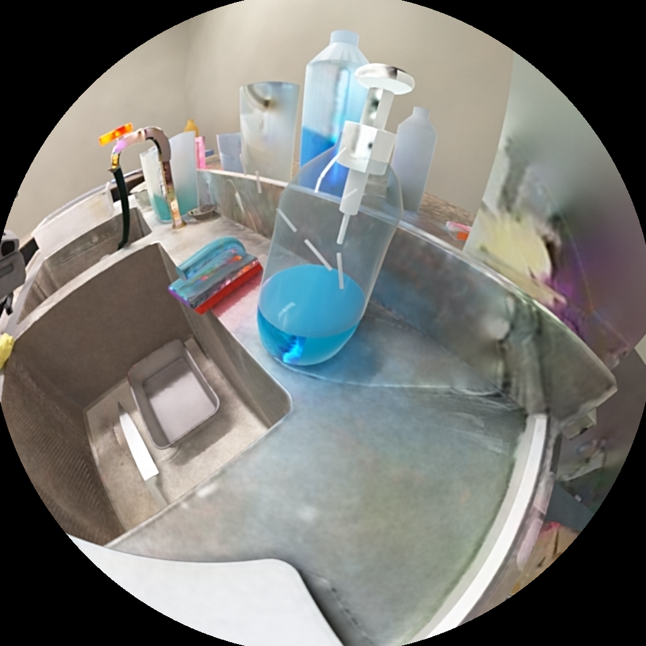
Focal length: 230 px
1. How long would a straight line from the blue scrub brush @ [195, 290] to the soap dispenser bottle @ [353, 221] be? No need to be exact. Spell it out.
twenty centimetres
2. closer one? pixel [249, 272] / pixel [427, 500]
pixel [427, 500]
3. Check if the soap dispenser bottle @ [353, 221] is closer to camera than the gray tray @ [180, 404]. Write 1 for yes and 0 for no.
1
